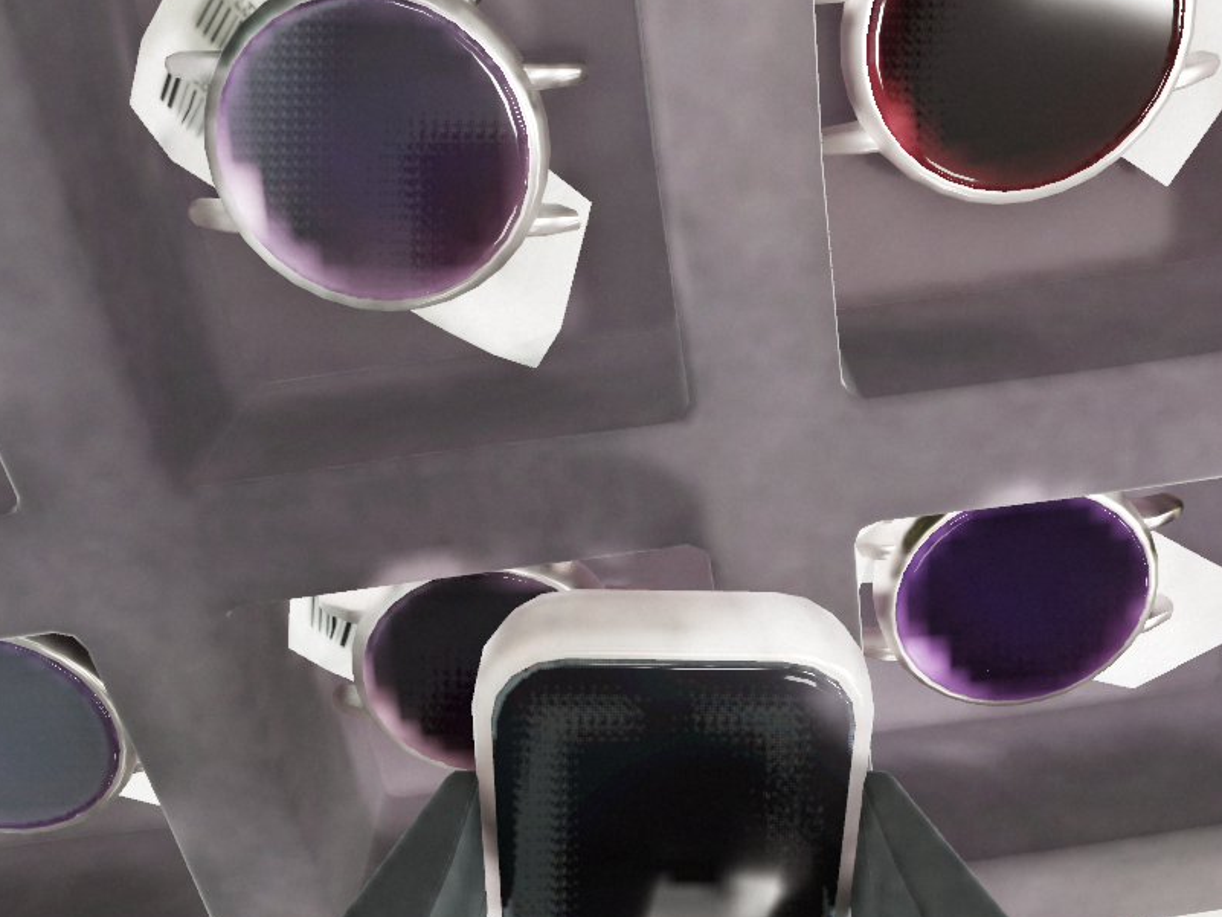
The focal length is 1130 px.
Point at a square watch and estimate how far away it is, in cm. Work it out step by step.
Pixel: (672, 818)
Edge pixels: (477, 775), (866, 775)
Size in the image = 866 - 477 = 389 px
Real size ≈ 3.6 cm
Depth = focal length × real size / size in the image = 1130 × 3.6 / 389 = 10.5 cm
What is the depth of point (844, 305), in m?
0.15
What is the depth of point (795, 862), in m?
0.11
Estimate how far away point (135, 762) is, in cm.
16.9
